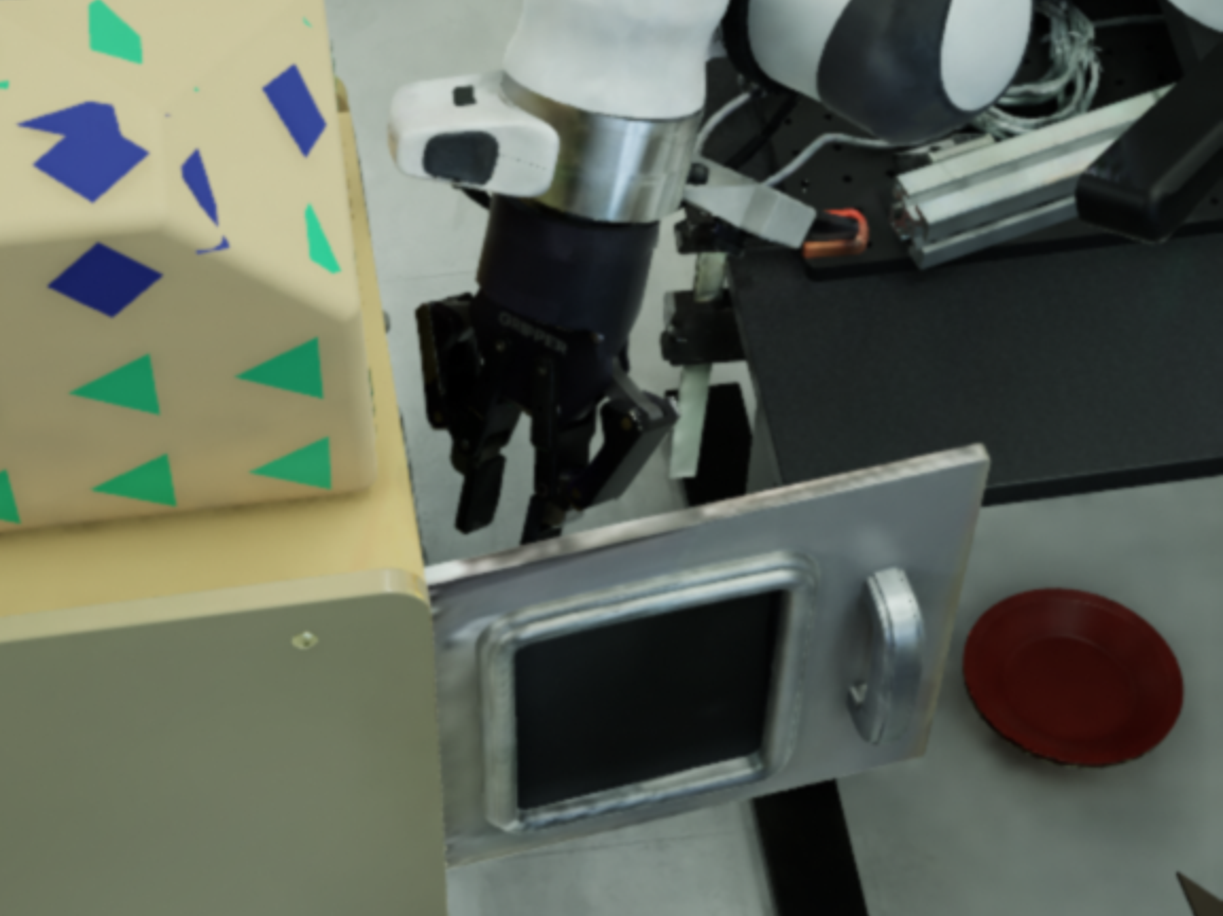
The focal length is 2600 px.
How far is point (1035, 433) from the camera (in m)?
1.416
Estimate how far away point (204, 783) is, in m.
1.085
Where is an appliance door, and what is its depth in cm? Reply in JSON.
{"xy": [808, 577], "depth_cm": 107.4}
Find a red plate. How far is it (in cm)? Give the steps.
Location: (1046, 698)
Endpoints: (973, 626), (1174, 726)
Size in pixels = sqrt((1174 - 973)^2 + (726 - 626)^2) = 225 px
Physical size: about 17.5 cm
Depth = focal length * physical size / size in pixels = 2600 * 17.5 / 225 = 202.2 cm
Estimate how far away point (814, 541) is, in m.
1.071
